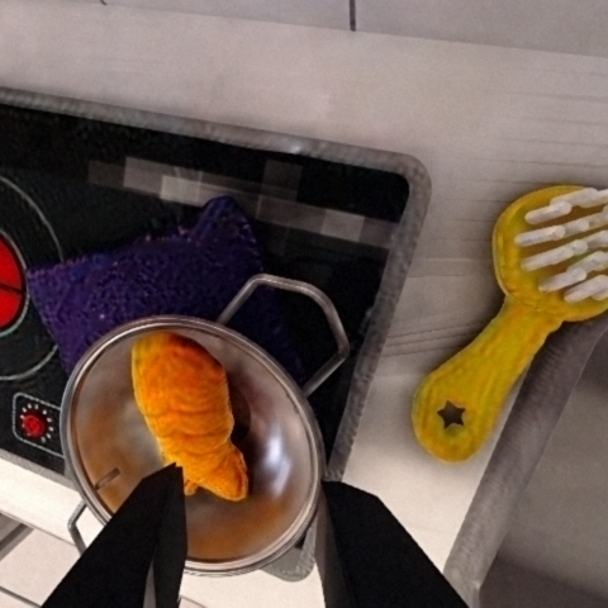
- Vertical direction from the gripper axis to the orange-yellow toy in wrist view: Up.
- move to the yellow utensil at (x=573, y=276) in tool frame: 3 in to the right, then 2 in up, then 1 in forward.
- wrist-cam vertical offset from the gripper axis to the point at (x=483, y=526): 2 in down.
- the orange-yellow toy side relative to gripper (left/right): Left.
- the point at (x=555, y=447) forward offset from fingertips along the gripper's axis: 4 in.
- approach-axis distance from the fingertips to the point at (x=483, y=526): 2 in.
- sideways alignment to the point at (x=483, y=526): 3 in to the right.
